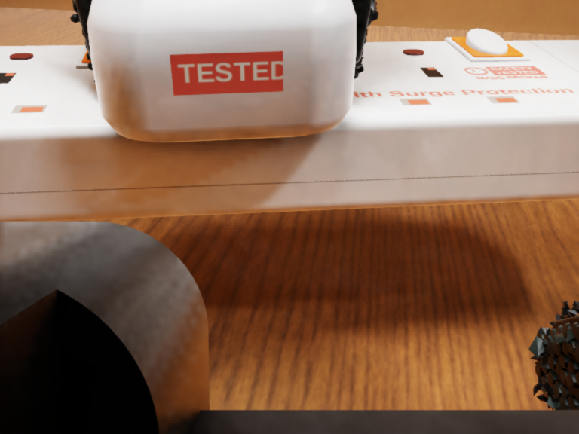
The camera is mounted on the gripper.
Query: What's the camera-distance offset of pixel <505, 297> beyond pixel <484, 392> (cm)? Roughly is fine. Tell me briefly.
Result: The gap is 4 centimetres.
Query: What's the camera-distance offset of pixel <509, 258> beyond pixel <117, 158> (cm)? Roughly is fine. Tell me briefly.
Result: The gap is 8 centimetres.
Query: Checking: how far is pixel <473, 189> from my camera right now (cm)? Roughly is fine. Tell me briefly.
Result: Its depth is about 15 centimetres.
Query: What's the straight distance from pixel <505, 297> over to pixel <27, 148> (cm)? Roughly is fine. Tell me briefly.
Result: approx 14 centimetres
